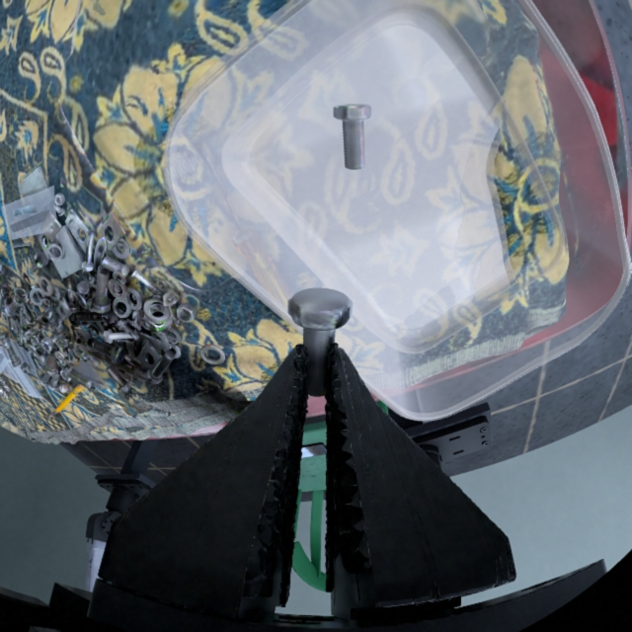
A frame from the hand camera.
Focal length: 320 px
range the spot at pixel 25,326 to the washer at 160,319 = 22.9 cm.
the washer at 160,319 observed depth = 25.0 cm.
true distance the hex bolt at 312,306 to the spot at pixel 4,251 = 37.4 cm.
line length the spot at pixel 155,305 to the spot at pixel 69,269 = 9.8 cm.
